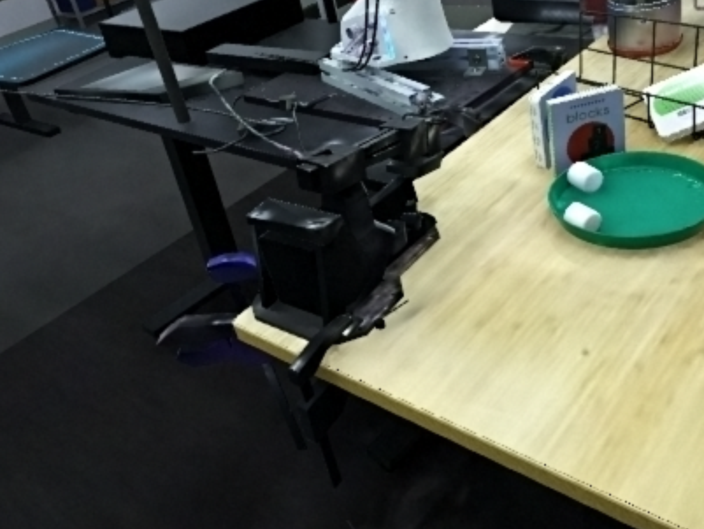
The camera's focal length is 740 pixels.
The distance between the lens and the point at [174, 37] is 63.7in.
The depth of the point at [148, 113] is 57.2in.
When the point at [627, 74] and the point at [696, 424] are compared by distance to the camera, the closer is the point at [696, 424].
